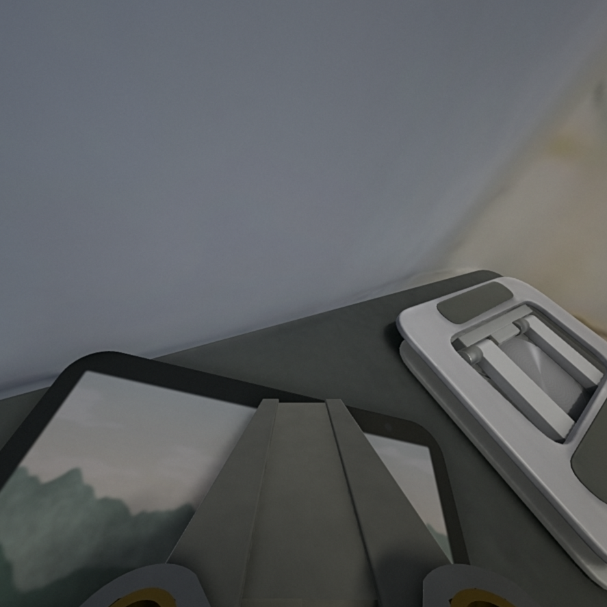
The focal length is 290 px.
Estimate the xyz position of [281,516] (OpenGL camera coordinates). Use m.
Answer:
(-0.003, -0.030, -0.039)

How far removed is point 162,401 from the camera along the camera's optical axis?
9.0 centimetres

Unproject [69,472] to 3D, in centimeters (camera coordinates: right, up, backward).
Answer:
(-5.9, -4.4, -7.1)

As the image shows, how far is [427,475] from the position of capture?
0.099m

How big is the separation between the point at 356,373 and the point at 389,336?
35 mm

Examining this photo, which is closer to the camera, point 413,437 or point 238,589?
point 238,589

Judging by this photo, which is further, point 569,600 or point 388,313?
point 388,313

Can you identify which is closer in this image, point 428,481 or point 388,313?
point 428,481

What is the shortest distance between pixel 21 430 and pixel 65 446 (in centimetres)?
1.2

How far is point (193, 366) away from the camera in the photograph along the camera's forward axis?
4.25 inches

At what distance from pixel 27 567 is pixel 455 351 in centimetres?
15.2

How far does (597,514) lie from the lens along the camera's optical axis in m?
0.098

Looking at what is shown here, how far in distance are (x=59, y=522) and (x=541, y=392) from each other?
0.185m

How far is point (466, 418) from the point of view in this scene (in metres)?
0.125

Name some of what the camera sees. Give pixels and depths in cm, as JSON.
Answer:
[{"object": "white folded tablet stand", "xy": [525, 423], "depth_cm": 11.6}]

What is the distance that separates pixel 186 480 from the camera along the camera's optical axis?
77mm

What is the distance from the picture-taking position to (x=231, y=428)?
0.297 feet

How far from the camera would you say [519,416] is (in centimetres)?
11.8
